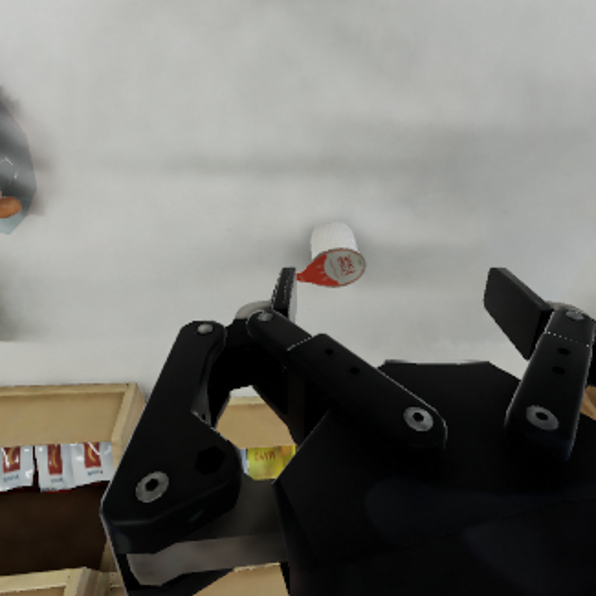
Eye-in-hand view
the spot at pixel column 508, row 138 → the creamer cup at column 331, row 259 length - 120 mm
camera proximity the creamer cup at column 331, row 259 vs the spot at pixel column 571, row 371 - the spot at pixel column 571, row 371
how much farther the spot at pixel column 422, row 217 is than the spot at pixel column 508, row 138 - 44 mm
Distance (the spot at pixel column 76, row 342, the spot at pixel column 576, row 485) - 330 mm
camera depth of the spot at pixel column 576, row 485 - 68 mm
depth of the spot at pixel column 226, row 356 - 112 mm
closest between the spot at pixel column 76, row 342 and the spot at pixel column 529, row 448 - the spot at pixel column 529, row 448
